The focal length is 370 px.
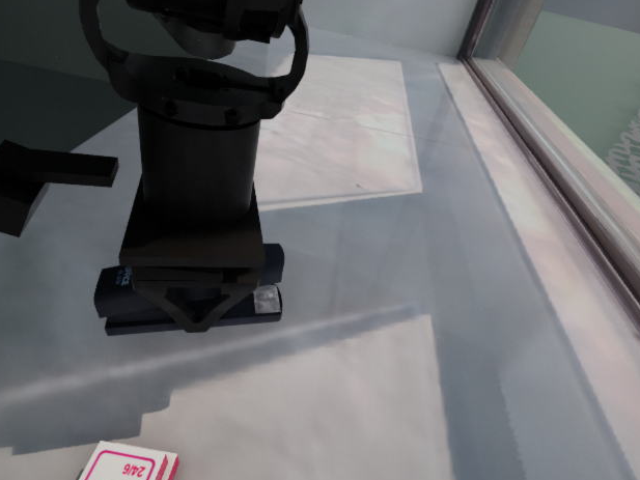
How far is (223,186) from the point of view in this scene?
0.583 ft

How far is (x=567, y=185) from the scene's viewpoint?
1.973 ft

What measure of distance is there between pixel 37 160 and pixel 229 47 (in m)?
0.108

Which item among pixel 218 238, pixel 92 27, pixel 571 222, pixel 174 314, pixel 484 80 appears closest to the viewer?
pixel 92 27

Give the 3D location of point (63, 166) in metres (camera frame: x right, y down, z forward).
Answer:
(-0.125, -0.036, 0.178)

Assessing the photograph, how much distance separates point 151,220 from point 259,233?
0.054 meters

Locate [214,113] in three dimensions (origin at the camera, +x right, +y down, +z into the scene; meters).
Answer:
(-0.043, -0.052, 0.150)

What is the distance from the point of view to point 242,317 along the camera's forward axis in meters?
0.263

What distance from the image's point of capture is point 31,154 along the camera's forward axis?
17.9 centimetres

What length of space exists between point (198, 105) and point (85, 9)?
4.8cm

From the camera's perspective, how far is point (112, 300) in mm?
226

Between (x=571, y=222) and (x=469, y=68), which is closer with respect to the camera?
(x=571, y=222)

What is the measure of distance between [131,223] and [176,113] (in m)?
0.063

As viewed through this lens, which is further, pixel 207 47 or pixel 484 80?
pixel 484 80

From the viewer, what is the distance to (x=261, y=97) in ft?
0.548

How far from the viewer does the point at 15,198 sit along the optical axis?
166mm

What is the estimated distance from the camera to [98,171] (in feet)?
0.594

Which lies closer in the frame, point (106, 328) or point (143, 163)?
point (143, 163)

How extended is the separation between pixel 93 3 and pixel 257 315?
0.197 m

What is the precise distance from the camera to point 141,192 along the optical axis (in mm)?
200

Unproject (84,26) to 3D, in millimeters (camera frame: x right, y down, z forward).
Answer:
(-86, -78, 133)

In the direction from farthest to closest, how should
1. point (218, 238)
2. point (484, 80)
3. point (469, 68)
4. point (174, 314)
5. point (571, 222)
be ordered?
point (469, 68) → point (484, 80) → point (571, 222) → point (174, 314) → point (218, 238)

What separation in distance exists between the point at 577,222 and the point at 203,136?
55.6 cm
